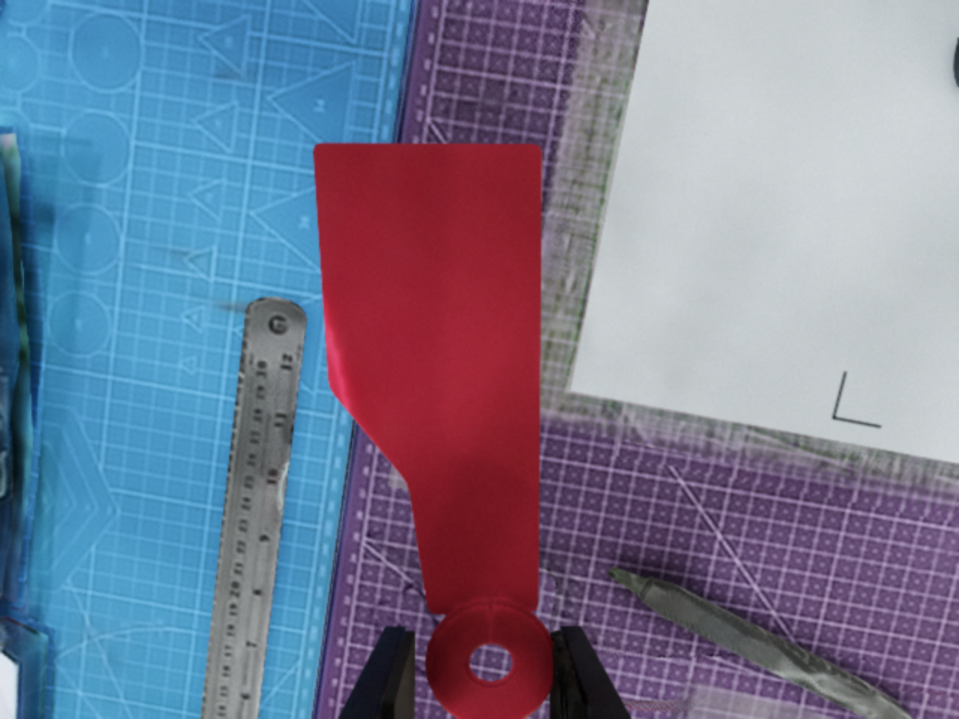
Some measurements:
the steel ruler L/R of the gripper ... Left
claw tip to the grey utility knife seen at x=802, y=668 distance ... 0.154 m
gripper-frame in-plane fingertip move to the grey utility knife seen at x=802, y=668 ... Right 0.134 m and down 0.028 m
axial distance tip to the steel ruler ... 0.077 m
